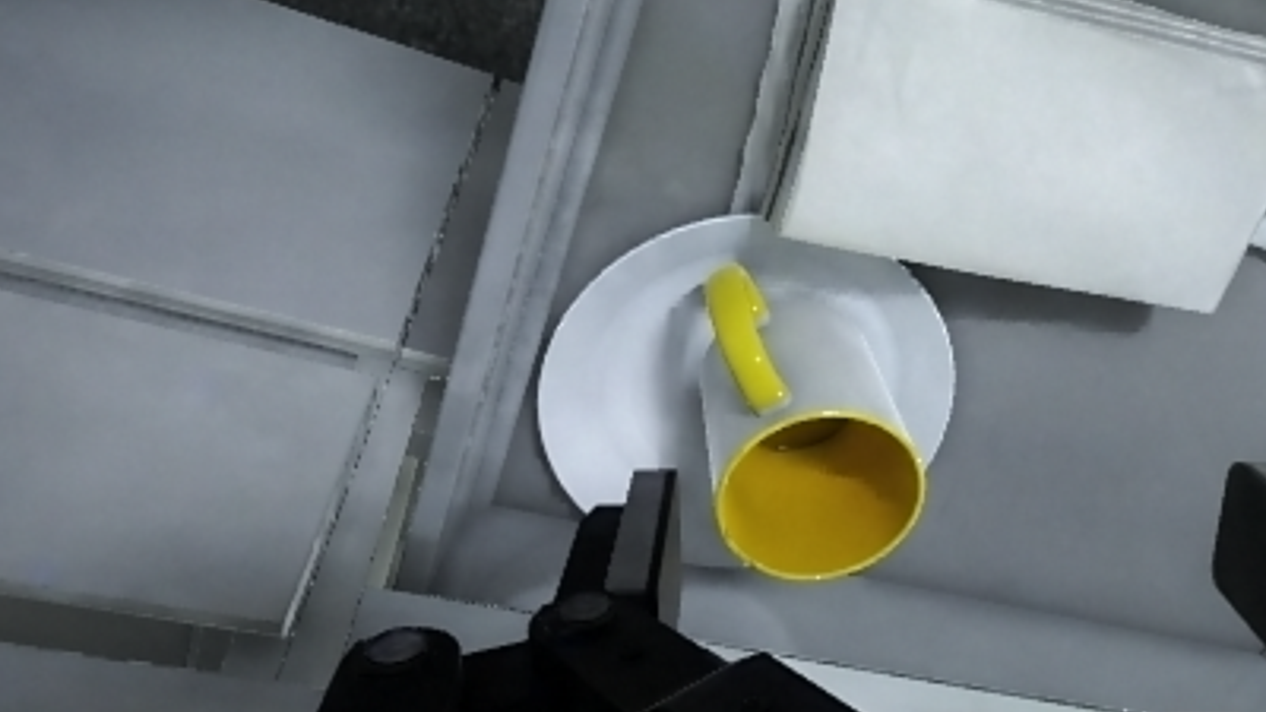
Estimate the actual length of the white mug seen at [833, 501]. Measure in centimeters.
12.1 cm
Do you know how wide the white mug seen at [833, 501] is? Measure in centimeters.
7.7 cm
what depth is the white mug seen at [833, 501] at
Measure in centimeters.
43.9 cm
